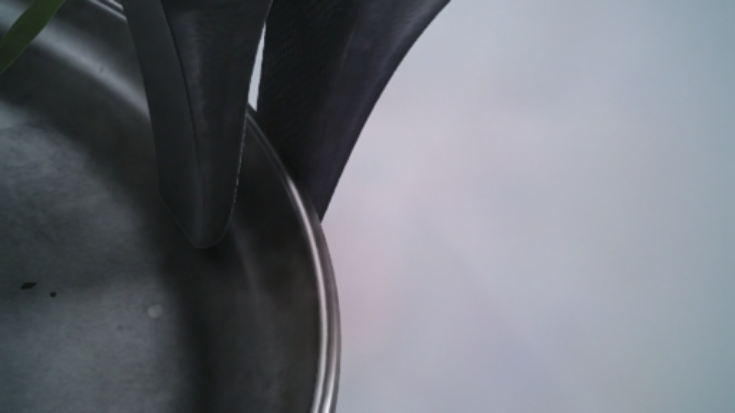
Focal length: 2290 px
deeper object, the spot at (563, 144) vs the spot at (10, 52) = spot at (563, 144)
the spot at (437, 353) range from camera (metres) = 0.480
depth to the spot at (691, 286) (metres) = 0.498
